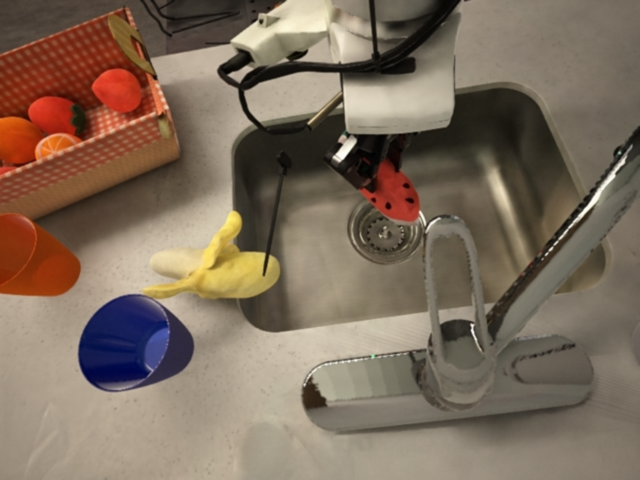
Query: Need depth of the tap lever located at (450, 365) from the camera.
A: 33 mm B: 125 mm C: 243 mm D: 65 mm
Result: C
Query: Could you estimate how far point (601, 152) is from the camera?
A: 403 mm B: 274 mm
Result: A
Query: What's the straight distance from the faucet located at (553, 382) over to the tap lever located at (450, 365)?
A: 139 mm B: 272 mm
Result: A
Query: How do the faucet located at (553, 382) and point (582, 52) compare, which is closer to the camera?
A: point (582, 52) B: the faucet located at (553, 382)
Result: B
